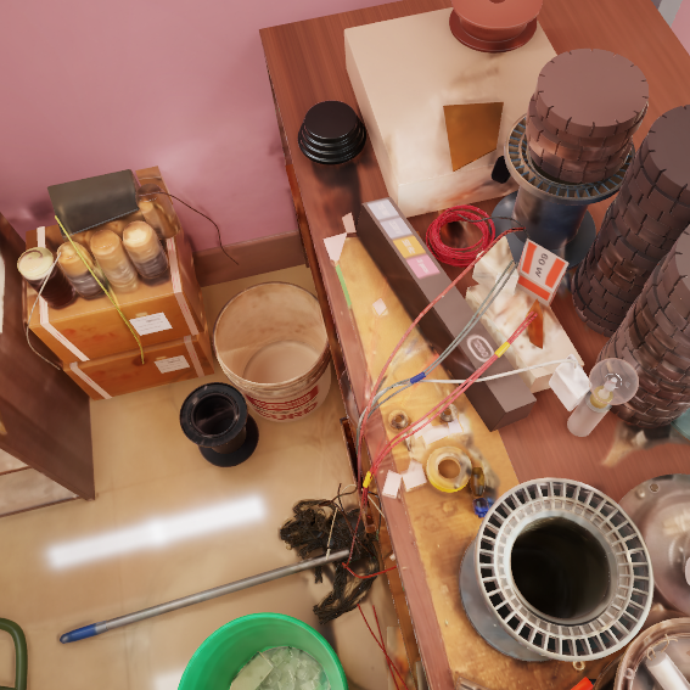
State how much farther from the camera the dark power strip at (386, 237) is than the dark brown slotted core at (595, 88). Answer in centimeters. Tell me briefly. My estimate is 17 centimeters.
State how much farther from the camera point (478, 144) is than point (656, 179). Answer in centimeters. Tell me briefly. My estimate is 30 centimeters.
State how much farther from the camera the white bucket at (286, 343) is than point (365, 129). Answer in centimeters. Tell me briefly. My estimate is 72 centimeters.
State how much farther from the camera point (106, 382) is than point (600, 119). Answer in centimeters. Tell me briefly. My estimate is 95 centimeters.
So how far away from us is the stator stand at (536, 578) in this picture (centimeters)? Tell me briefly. Roughly 76 centimeters.
